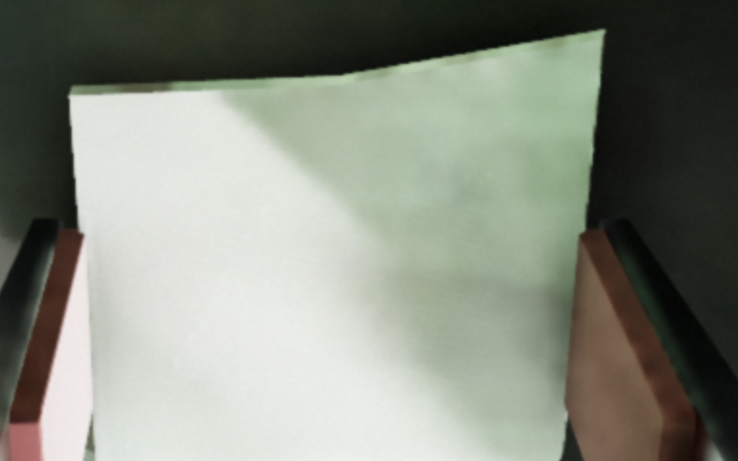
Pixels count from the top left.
Can you tell me which is farther away, the white paper scrap seen at <248, 365> or the point at <64, 450>?
The white paper scrap seen at <248, 365>
Is the point at <460, 134> farther from the camera than the point at <642, 183>, or is it the other way around?
The point at <642, 183>
From where this photo was taken, how far away is the point at <587, 37>? Round it.
7 inches
Estimate the distance between the camera and the point at <115, 219>. Round it.
7 inches
Report the depth value at the point at <632, 51>. Round it.
7 inches
Need depth of the point at <556, 370> from the camera. Round it.
7 inches
